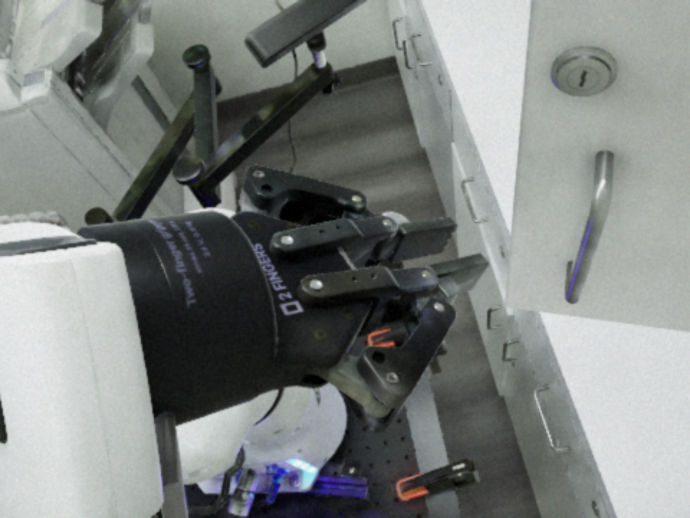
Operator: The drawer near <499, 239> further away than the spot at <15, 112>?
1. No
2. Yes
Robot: 1
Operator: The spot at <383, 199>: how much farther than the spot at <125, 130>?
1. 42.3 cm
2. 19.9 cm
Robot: 1
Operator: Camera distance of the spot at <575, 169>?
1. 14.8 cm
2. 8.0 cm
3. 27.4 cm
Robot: 3
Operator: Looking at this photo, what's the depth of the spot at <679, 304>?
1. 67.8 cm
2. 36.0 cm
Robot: 2
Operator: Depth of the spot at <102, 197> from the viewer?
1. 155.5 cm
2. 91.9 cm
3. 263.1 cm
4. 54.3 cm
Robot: 1
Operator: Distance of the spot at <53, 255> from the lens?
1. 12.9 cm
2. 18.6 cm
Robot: 1
